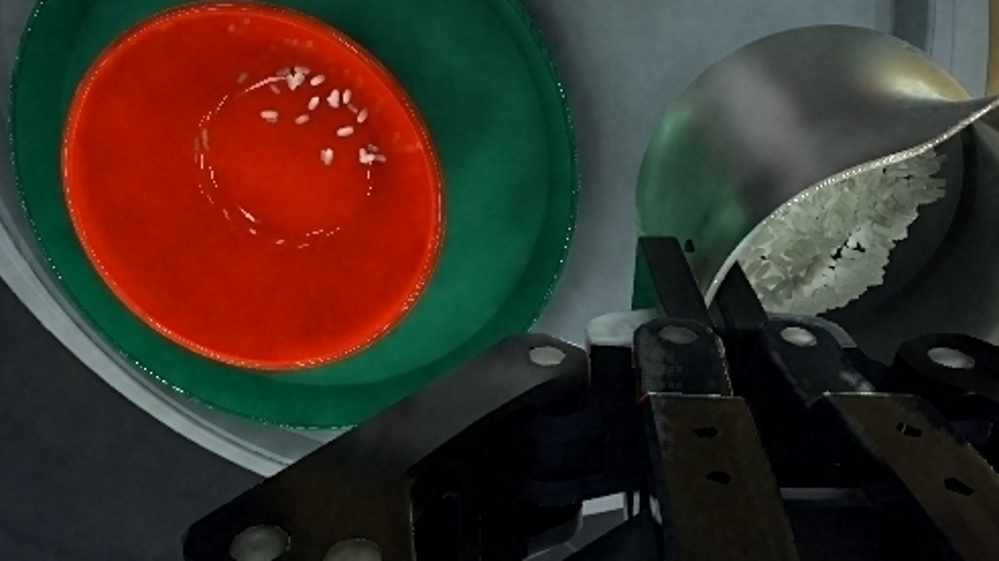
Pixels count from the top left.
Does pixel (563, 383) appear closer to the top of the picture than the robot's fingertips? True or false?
false
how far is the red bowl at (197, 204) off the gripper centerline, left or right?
left by 13.5 cm
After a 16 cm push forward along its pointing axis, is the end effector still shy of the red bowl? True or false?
false
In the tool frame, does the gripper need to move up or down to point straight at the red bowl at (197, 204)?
down
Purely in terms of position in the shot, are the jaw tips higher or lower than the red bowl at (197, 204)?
lower
